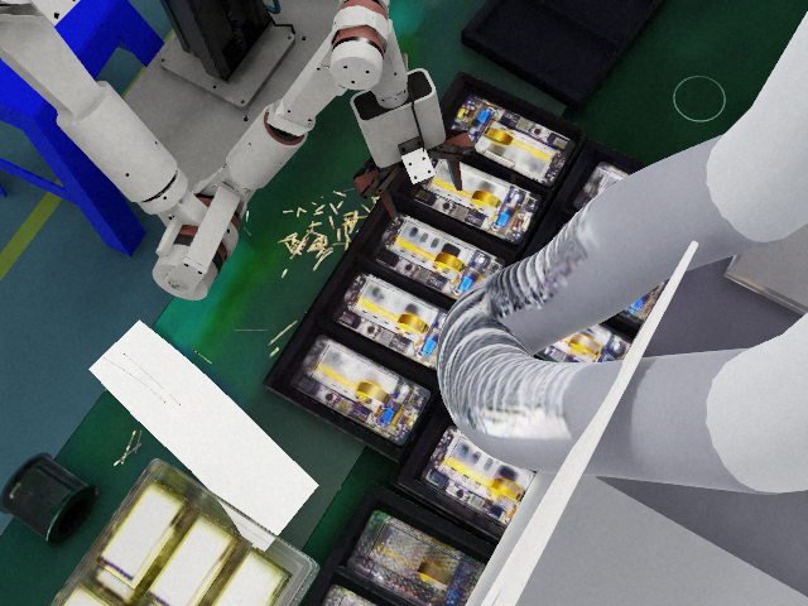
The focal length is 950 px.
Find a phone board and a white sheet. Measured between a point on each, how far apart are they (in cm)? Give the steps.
Phone board: at (332, 388), depth ≈ 113.9 cm
White sheet: at (268, 472), depth ≈ 112.3 cm
Gap across the image ≈ 12.4 cm
Depth gap = 113.9 - 112.3 = 1.6 cm
Straight-line distance = √(gap across the image² + depth gap²) = √(12.4² + 1.6²) = 12.5 cm
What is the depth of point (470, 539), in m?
1.064
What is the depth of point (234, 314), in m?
1.192
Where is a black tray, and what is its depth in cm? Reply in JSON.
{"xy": [573, 187], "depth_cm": 116.8}
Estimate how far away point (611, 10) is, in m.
1.295
